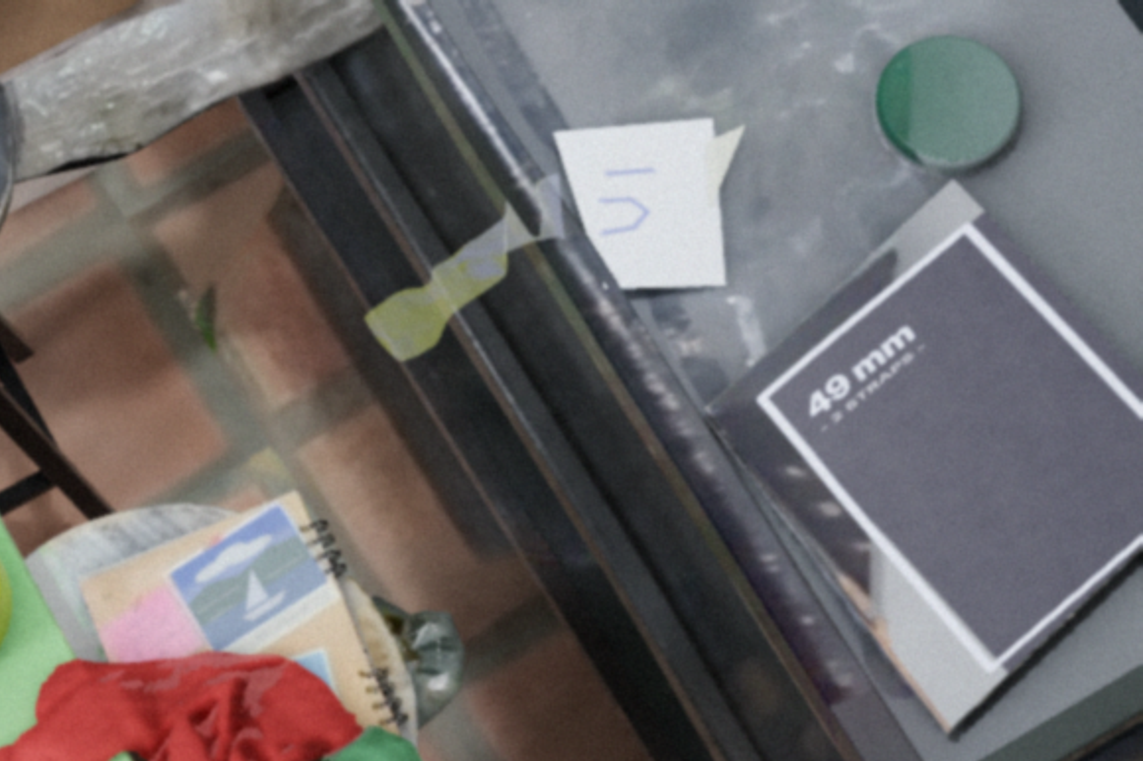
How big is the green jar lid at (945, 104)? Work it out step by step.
Physical size ~ 8.0 cm
Opposite edges: (874, 104), (1022, 104)
Size in the image = 1022 - 874 = 148 px
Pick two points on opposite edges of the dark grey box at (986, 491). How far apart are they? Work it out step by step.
Physical size ~ 20.7 cm
Opposite edges: (815, 307), (1087, 600)
Size in the image = sqrt((1087 - 815)**2 + (600 - 307)**2) = 400 px
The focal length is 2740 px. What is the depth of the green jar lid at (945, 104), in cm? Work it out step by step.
Distance from the camera = focal length * physical size / size in the image = 2740 * 8.0 / 148 = 148.1 cm
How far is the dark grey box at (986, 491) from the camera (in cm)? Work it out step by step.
Distance from the camera = focal length * physical size / size in the image = 2740 * 20.7 / 400 = 141.8 cm
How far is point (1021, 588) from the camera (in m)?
1.39
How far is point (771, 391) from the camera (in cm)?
143.0
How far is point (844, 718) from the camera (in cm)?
138.0
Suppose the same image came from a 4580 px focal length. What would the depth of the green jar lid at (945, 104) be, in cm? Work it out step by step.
Distance from the camera = focal length * physical size / size in the image = 4580 * 8.0 / 148 = 247.6 cm
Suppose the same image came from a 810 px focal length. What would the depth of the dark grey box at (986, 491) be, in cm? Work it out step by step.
Distance from the camera = focal length * physical size / size in the image = 810 * 20.7 / 400 = 41.9 cm
